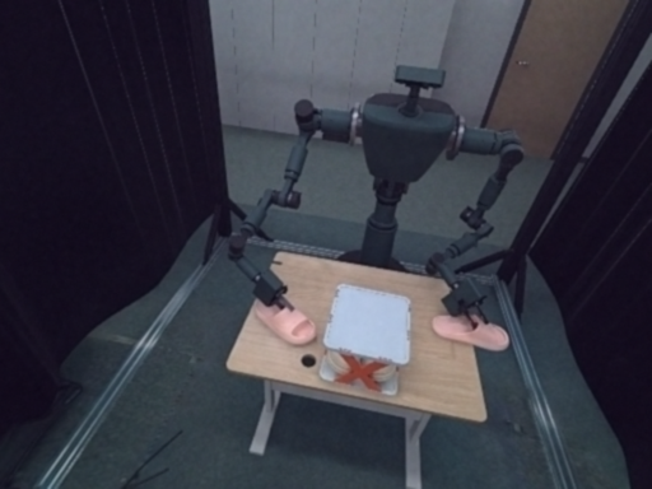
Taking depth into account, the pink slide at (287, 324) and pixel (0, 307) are 1.1 metres apart.
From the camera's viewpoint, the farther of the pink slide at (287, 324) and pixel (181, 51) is pixel (181, 51).
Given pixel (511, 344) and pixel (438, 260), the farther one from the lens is pixel (511, 344).
